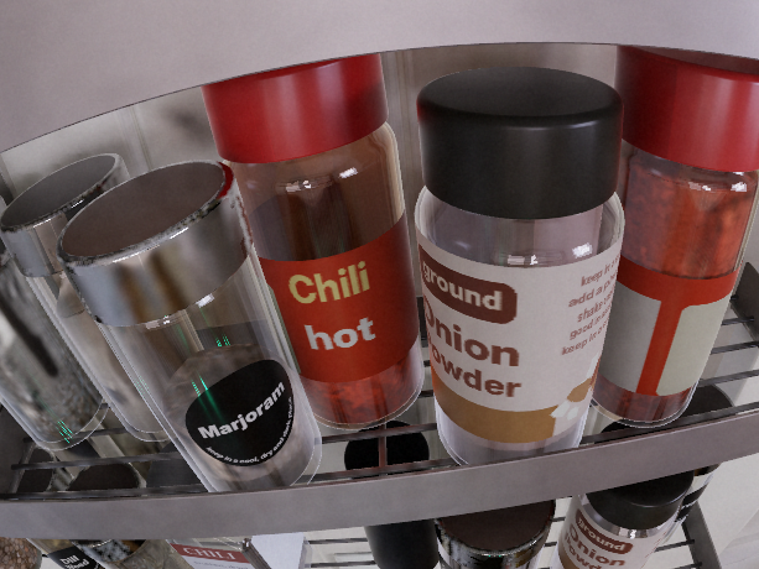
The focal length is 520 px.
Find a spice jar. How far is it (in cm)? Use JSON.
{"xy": [524, 350], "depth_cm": 10.7}
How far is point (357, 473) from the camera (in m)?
0.15
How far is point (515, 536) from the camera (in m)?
0.17
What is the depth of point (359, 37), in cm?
5.7
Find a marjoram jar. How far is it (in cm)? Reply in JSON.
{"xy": [219, 359], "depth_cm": 10.6}
